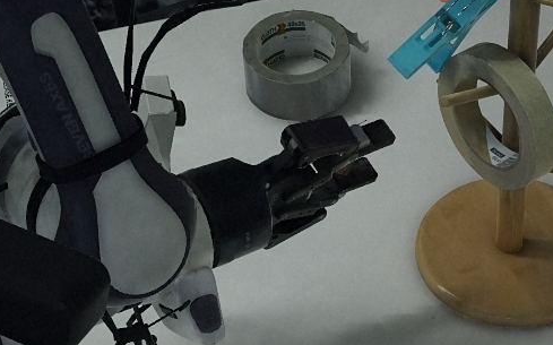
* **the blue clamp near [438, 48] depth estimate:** 129 centimeters
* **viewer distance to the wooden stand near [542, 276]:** 147 centimeters
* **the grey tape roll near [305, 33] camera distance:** 167 centimeters
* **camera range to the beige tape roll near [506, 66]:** 130 centimeters
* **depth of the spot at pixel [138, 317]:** 137 centimeters
